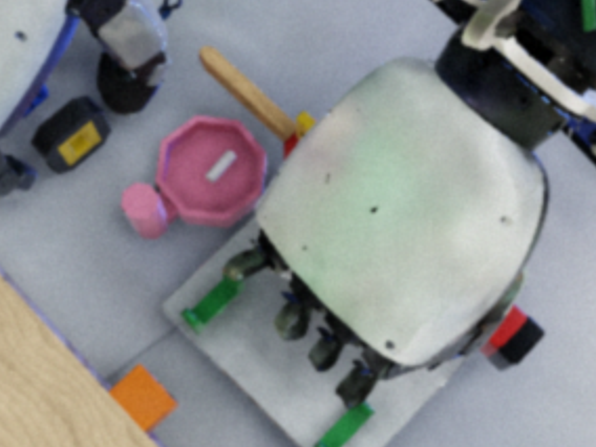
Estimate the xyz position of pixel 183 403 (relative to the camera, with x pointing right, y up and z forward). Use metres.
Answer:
(-0.059, -0.094, 0.487)

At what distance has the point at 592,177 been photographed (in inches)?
20.61

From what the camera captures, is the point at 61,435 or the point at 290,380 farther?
the point at 290,380

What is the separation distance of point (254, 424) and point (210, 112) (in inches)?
6.85

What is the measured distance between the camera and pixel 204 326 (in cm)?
47.0

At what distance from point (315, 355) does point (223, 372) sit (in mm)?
139

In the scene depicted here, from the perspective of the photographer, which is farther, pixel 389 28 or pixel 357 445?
pixel 389 28

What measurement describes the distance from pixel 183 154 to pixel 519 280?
226mm

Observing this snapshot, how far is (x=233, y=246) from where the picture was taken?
48.6 centimetres

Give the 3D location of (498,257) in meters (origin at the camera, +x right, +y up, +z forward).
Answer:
(0.066, -0.011, 0.308)

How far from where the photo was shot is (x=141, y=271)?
50.6cm

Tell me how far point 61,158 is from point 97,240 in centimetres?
4.7

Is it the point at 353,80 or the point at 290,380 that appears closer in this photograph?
the point at 290,380

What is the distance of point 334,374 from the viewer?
1.538 ft

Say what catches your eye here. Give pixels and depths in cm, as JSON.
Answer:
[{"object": "dish", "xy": [200, 147], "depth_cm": 52.1}, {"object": "case", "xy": [59, 431], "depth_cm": 43.7}]

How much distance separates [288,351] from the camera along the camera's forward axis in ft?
1.548

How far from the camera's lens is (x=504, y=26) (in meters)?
0.273

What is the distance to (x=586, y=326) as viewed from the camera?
0.500m
